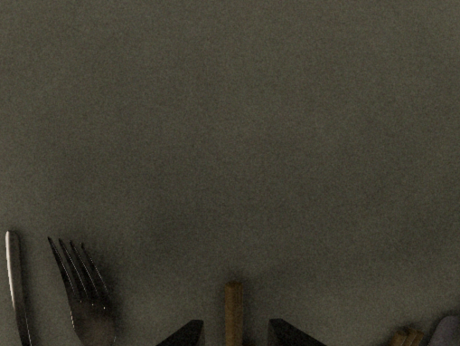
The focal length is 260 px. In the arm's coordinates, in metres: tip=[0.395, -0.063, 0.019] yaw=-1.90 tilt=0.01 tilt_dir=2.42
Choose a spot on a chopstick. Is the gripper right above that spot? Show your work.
Chopstick: pixel (235, 312)
Going straight down, the gripper lands at: (235, 314)
Gap right in the image ≈ 0.000 m
Gap up in the image ≈ 0.001 m
Image right, in the arm's axes = (cos(yaw), sin(yaw)) = (cos(-1.90), sin(-1.90)) = (-0.323, -0.946)
Image up, in the arm's axes = (-sin(yaw), cos(yaw)) = (0.946, -0.323)
Move = gap right × image right + gap up × image up = 0.000 × (-0.323, -0.946) + 0.001 × (0.946, -0.323) = (0.001, 0.000) m
New position = tip + move = (0.395, -0.063) + (0.001, 0.000) = (0.396, -0.063) m
Length of the move = √(0.001² + 0.000²) = 0.001 m
Lined up (within 0.02 m)? 0.001 < 0.02, so yes
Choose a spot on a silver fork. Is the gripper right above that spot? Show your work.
Silver fork: pixel (95, 337)
Going straight down, the gripper lands at: (235, 314)
Gap right in the image ≈ -0.063 m
Gap up in the image ≈ -0.020 m
Image right, in the arm's axes = (cos(yaw), sin(yaw)) = (cos(-1.90), sin(-1.90)) = (-0.323, -0.946)
Image up, in the arm's axes = (-sin(yaw), cos(yaw)) = (0.946, -0.323)
Move = gap right × image right + gap up × image up = -0.063 × (-0.323, -0.946) + (-0.020) × (0.946, -0.323) = (0.001, 0.066) m
New position = tip + move = (0.395, -0.063) + (0.001, 0.066) = (0.396, 0.003) m
Length of the move = √(0.001² + 0.066²) = 0.066 m
Lined up (within 0.02 m)? 0.066 ≥ 0.02, so no
